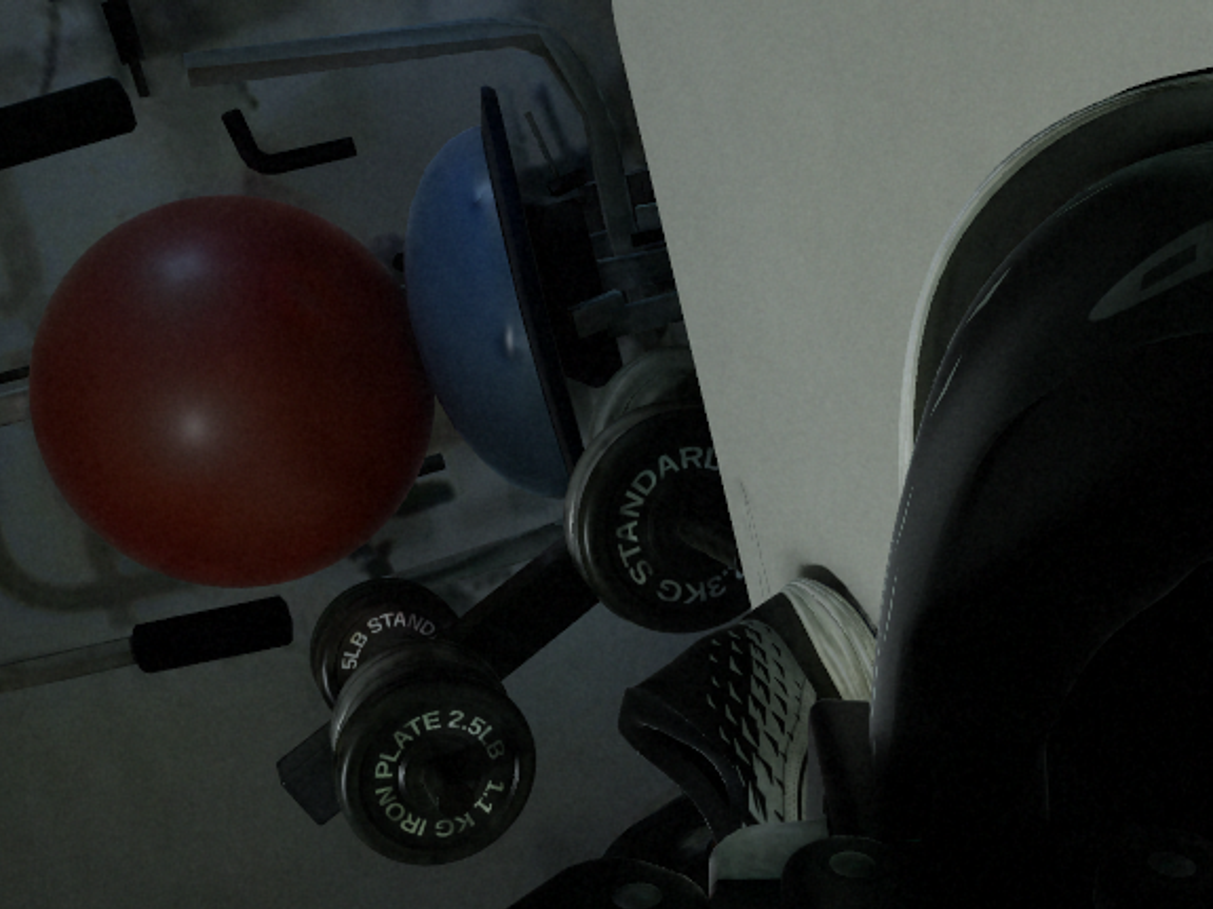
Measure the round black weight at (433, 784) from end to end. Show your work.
Physical span ≈ 15.2 cm
Endpoints: (433, 639), (433, 866)
Span in the image = 866 - 639 = 227 px
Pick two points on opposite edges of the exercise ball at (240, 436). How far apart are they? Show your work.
Physical span ≈ 54.8 cm
Endpoints: (173, 201), (282, 581)
Span in the image = √((282 - 173)² + (581 - 201)²) = 395 px
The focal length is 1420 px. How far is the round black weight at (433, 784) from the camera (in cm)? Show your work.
Depth = focal length × physical span / span in the image = 1420 × 15.2 / 227 = 95.1 cm
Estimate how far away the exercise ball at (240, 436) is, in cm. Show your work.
Depth = focal length × physical span / span in the image = 1420 × 54.8 / 395 = 197.0 cm
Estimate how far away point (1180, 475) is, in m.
0.100
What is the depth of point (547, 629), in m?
1.045
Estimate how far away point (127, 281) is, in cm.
187.6
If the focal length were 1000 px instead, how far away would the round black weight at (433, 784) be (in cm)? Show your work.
Depth = focal length × physical span / span in the image = 1000 × 15.2 / 227 = 67.0 cm
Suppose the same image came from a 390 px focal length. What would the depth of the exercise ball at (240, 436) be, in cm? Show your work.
Depth = focal length × physical span / span in the image = 390 × 54.8 / 395 = 54.1 cm
